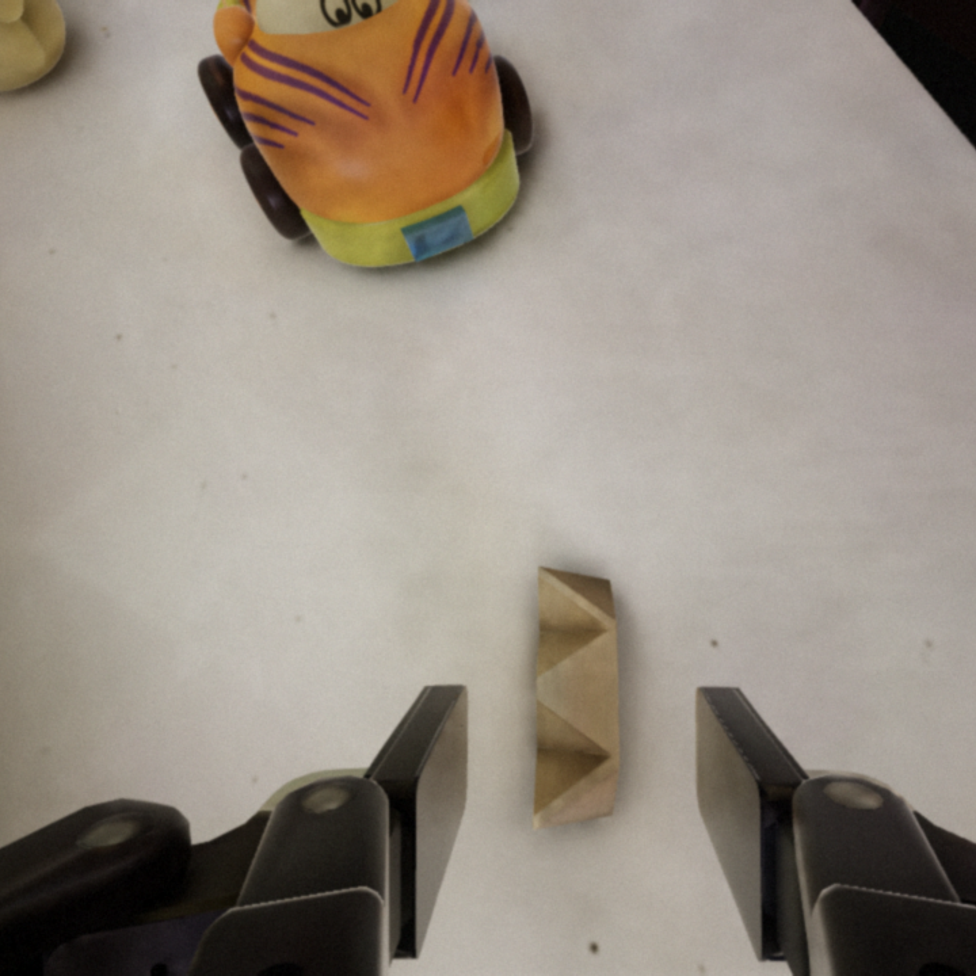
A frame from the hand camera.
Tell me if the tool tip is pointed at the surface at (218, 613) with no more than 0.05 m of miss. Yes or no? No
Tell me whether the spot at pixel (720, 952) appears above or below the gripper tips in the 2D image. The spot at pixel (720, 952) appears below the gripper tips in the 2D image.
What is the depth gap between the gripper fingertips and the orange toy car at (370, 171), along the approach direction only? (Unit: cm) Estimated 7.5 cm.
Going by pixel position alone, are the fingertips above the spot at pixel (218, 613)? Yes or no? No.
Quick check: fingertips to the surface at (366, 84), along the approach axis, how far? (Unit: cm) 6.8 cm from the fingertips.
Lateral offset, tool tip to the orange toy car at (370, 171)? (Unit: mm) 59 mm to the left.
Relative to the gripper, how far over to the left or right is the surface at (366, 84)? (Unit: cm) Roughly 5.8 cm to the left.
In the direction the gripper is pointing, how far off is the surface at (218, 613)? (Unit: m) Estimated 0.078 m.
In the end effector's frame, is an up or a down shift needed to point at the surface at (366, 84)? Move up.
